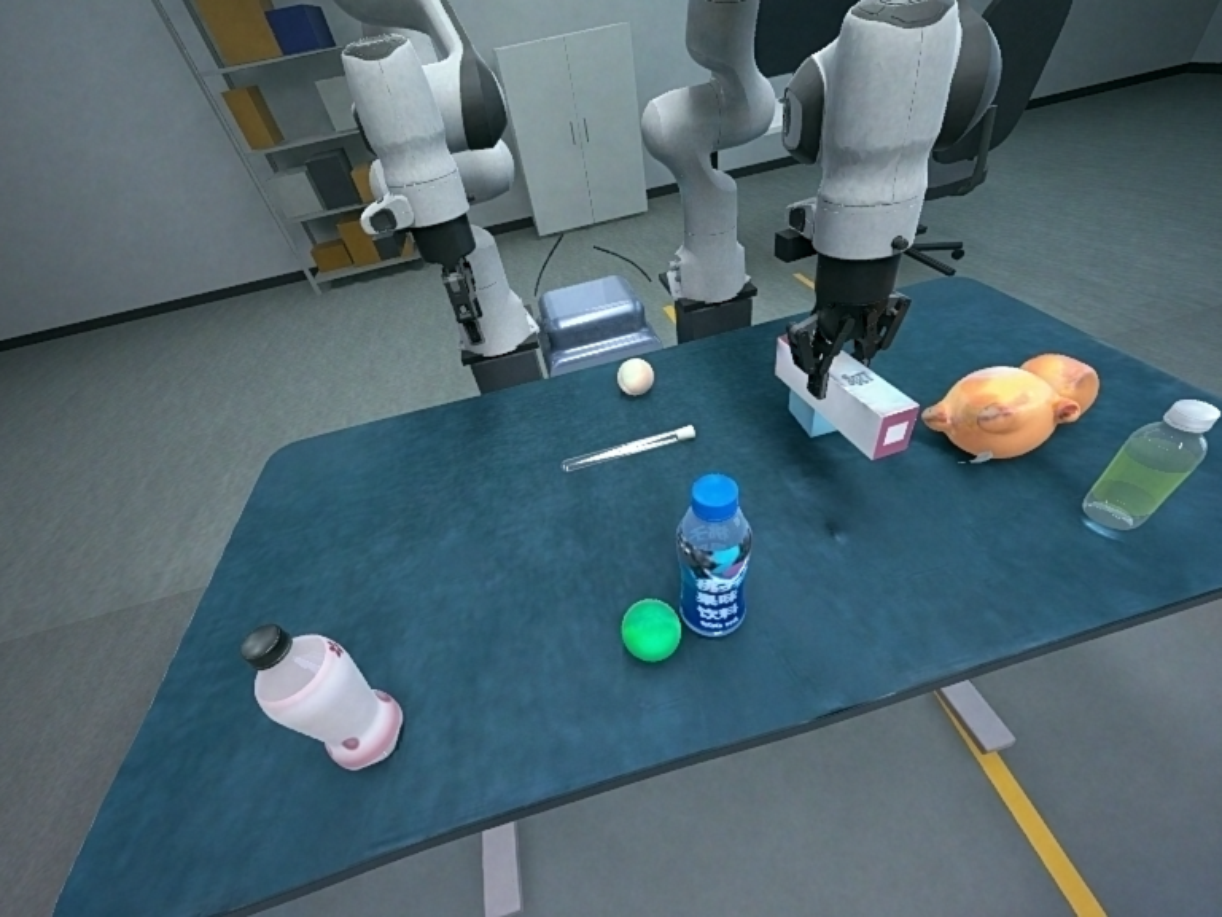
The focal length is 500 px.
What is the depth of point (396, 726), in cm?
49.2
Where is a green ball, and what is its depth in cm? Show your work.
Position in the image: (646, 624)
Edges: (651, 600), (651, 660)
Span in pixels = 660 − 600 = 60 px
Actual span ≈ 5.8 cm
Distance = focal length × actual span ÷ span in pixels = 500 × 5.8 ÷ 60 = 48.3 cm
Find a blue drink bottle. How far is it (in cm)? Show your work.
Position in the image: (718, 546)
Edges: (681, 571), (746, 571)
Span in pixels = 746 − 681 = 65 px
Actual span ≈ 6.0 cm
Distance = focal length × actual span ÷ span in pixels = 500 × 6.0 ÷ 65 = 46.2 cm
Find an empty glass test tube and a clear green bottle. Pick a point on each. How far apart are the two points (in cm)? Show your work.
Empty glass test tube: pixel (675, 438), depth ≈ 77.6 cm
Clear green bottle: pixel (1130, 472), depth ≈ 51.7 cm
Difference in the image plane ≈ 43.9 cm
Depth difference = 77.6 − 51.7 = 25.9 cm
Total distance = √(difference in the image plane² + depth difference²) = √(43.9² + 25.9²) = 51.0 cm
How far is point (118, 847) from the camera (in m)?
0.48
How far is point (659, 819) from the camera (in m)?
1.05
